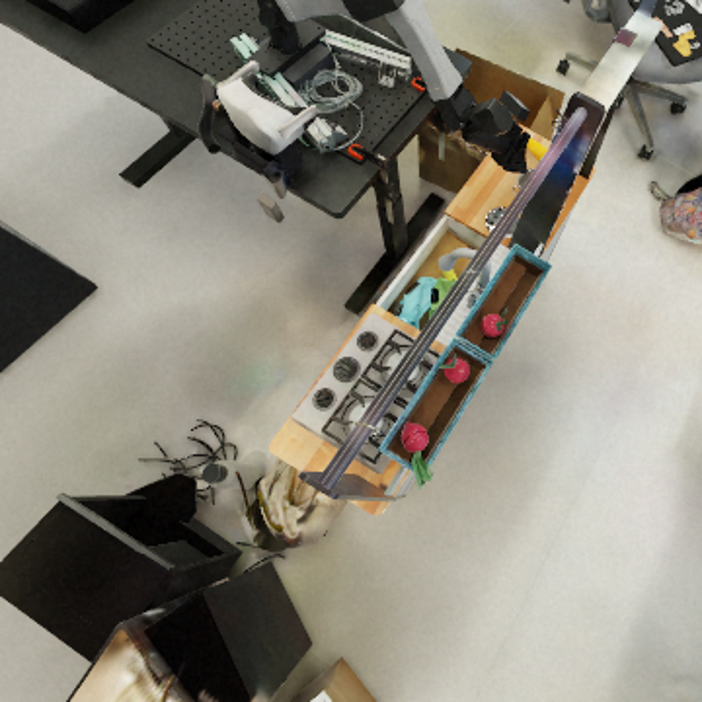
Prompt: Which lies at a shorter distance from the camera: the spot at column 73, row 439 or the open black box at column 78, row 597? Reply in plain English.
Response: Pretty sure it's the open black box at column 78, row 597.

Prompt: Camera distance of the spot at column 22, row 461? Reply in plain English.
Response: Around 1.78 metres.

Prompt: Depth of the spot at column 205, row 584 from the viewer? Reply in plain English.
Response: It's 1.44 metres away.

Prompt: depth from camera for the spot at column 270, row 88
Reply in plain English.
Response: Around 1.13 metres.

